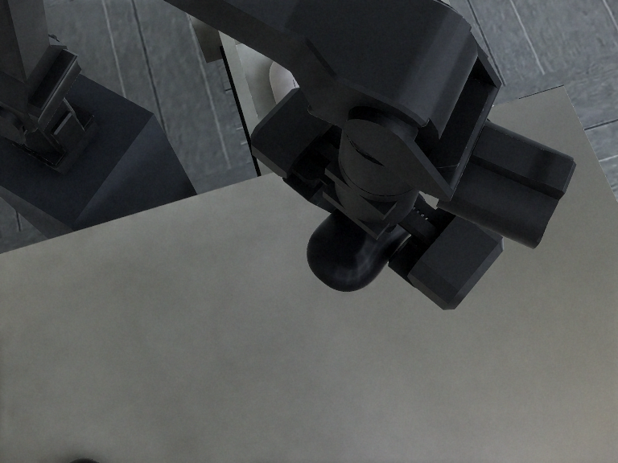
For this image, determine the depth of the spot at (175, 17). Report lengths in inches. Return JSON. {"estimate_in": 69.0}
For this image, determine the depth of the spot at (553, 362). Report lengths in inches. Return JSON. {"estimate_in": 27.8}
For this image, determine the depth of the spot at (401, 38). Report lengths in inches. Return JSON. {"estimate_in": 15.4}
